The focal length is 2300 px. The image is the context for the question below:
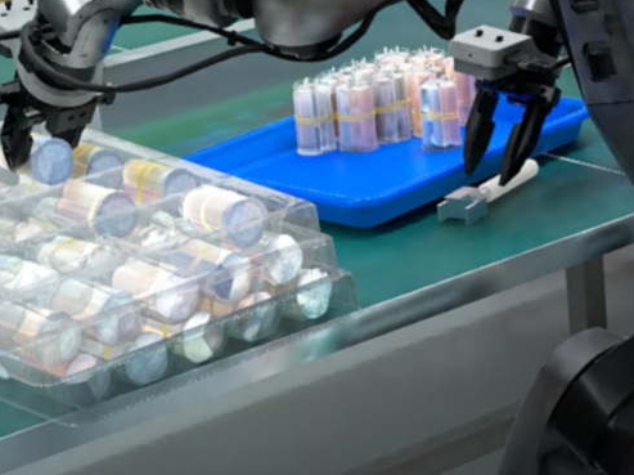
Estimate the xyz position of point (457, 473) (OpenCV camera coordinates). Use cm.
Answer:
(19.7, 33.1, 323.1)

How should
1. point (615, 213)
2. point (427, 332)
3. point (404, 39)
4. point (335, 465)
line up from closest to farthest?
point (615, 213) < point (404, 39) < point (335, 465) < point (427, 332)

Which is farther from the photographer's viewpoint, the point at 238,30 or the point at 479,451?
the point at 479,451

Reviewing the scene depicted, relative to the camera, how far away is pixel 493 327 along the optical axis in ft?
12.335

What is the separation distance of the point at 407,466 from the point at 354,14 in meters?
1.432

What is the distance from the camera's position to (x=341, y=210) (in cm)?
192.9

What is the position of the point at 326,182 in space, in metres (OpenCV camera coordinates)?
(0.008, -0.049, 2.048)

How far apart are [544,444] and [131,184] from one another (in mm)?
382

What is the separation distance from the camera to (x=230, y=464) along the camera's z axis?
333.6cm

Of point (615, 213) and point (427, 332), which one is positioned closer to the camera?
point (615, 213)

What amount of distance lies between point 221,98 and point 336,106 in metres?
0.267

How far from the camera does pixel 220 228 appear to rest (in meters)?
1.672

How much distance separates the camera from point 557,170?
2036mm

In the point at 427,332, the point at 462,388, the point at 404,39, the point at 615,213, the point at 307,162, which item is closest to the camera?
the point at 615,213

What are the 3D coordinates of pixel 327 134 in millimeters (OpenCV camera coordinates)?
(10, -95, 2133)

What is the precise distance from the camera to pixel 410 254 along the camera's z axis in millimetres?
1857

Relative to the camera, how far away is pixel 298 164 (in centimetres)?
211.0

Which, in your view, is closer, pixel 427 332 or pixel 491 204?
pixel 491 204

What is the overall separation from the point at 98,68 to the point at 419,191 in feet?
1.141

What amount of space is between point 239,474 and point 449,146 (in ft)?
4.226

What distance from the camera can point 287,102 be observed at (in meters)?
2.350

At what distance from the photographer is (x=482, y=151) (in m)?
1.970

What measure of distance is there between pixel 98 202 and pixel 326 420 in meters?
1.783
